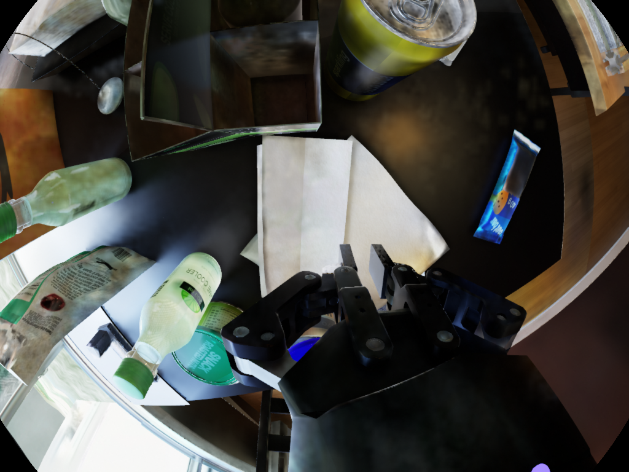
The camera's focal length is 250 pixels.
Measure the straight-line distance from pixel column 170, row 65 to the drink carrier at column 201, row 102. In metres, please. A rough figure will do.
0.03 m
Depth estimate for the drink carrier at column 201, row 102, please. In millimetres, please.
92 mm
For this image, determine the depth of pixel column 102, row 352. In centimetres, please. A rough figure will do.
26 cm
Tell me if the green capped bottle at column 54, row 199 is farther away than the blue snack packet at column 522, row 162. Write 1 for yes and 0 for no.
0
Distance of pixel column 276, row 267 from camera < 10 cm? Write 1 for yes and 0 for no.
0
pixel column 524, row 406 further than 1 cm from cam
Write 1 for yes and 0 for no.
1
